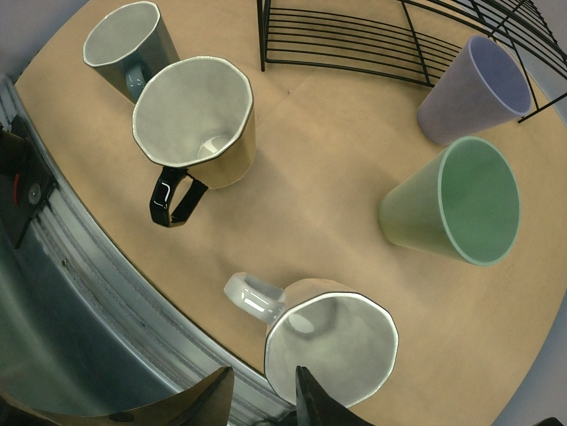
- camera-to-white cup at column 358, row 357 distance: 17cm.
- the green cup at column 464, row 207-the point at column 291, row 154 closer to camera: The green cup at column 464, row 207.
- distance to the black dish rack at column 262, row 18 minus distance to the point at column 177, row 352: -5cm.
